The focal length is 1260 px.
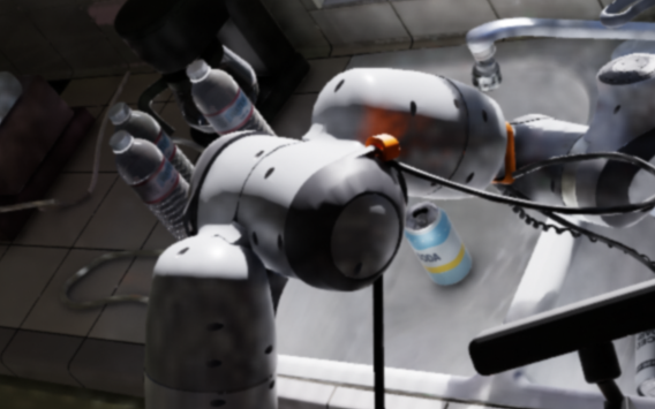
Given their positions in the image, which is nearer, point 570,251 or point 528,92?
point 570,251

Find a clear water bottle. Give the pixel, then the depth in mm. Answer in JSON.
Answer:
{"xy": [240, 111], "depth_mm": 1717}

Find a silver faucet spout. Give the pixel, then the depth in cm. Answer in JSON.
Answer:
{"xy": [649, 31], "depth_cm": 145.2}

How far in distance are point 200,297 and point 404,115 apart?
0.230 m

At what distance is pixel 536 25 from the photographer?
1.427 meters

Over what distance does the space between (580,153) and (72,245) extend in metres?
0.931

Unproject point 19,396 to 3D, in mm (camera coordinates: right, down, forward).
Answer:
(-466, 291, 1894)

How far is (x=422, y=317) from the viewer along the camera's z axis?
1.795 meters

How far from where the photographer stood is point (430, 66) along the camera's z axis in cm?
176.1

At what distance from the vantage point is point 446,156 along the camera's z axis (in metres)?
1.078

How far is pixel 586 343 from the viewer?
2.902 feet

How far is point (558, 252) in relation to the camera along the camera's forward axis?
1414mm

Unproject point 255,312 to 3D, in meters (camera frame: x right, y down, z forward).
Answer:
(-0.057, 0.086, 0.998)

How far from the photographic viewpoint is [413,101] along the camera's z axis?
3.469ft

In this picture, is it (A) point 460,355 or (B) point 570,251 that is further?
(A) point 460,355

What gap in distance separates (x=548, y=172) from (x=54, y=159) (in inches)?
40.86

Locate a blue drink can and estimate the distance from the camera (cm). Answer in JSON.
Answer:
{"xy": [429, 220], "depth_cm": 174.5}

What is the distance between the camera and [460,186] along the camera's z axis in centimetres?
99.3

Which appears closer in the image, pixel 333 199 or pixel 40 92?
pixel 333 199

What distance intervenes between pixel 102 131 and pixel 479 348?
4.268ft
